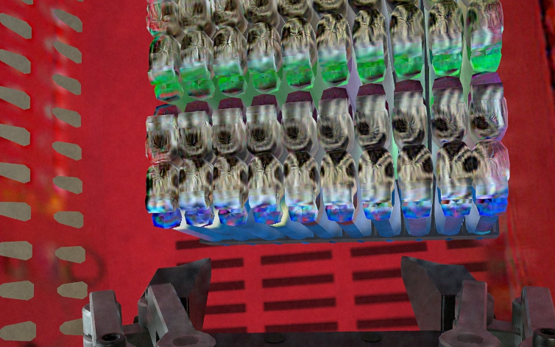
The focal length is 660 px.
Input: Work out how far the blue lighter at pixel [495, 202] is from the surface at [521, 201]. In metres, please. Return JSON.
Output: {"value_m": 0.078}
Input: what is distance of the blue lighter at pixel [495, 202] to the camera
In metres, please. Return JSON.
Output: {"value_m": 0.211}
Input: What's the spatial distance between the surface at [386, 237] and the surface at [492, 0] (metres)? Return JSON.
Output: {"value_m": 0.104}
